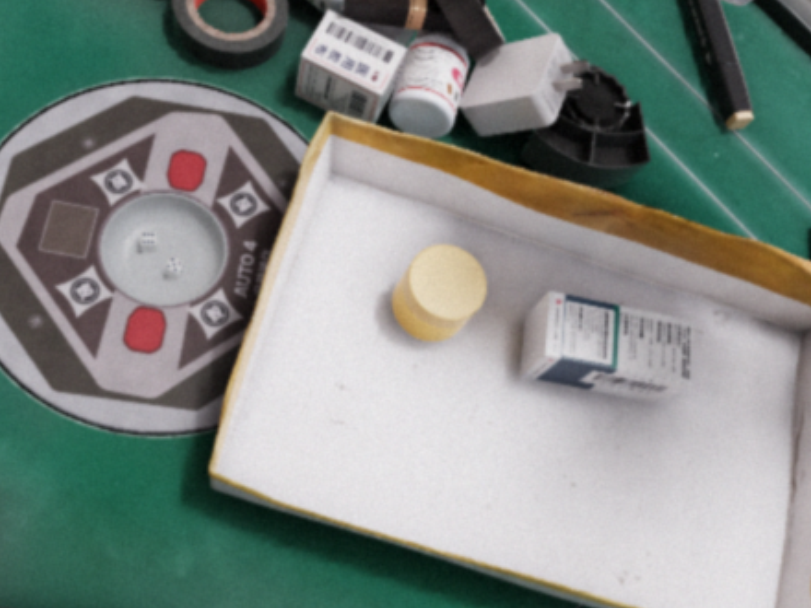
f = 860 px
Width across the white medicine carton near column 629, row 367, please.
=> ~1.9 inches
I'm curious how long the white medicine carton near column 629, row 367 is.
=> ~3.3 inches
